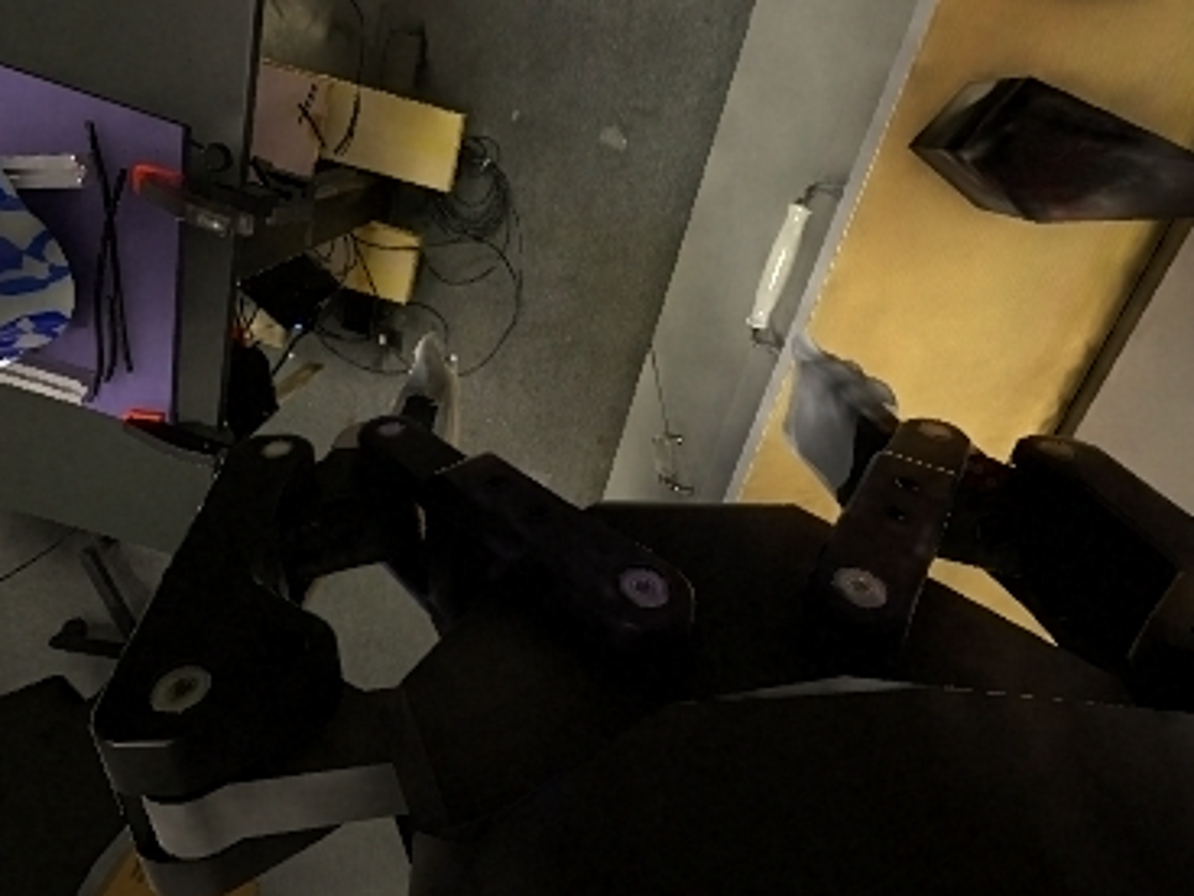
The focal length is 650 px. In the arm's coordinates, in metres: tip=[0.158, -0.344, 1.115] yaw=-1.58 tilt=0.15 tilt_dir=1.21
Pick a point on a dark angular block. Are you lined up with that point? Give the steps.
Dark angular block: pixel (997, 141)
Where the gripper would land: (606, 151)
Error right in the image ≈ 0.192 m
Error up in the image ≈ 0.051 m
Image right, in the arm's axes = (cos(yaw), sin(yaw)) = (cos(-1.58), sin(-1.58)) = (-0.009, -1.000)
Image up, in the arm's axes = (-sin(yaw), cos(yaw)) = (1.000, -0.009)
Move = error right · image right + error up · image up = 0.192 · (-0.009, -1.000) + 0.051 · (1.000, -0.009) = (0.049, -0.192) m
New position = tip + move = (0.158, -0.344) + (0.049, -0.192) = (0.207, -0.536) m
Distance to move = √(0.049² + (-0.192)²) = 0.198 m
Lined up (within 0.02 m)? 0.198 ≥ 0.02, so no
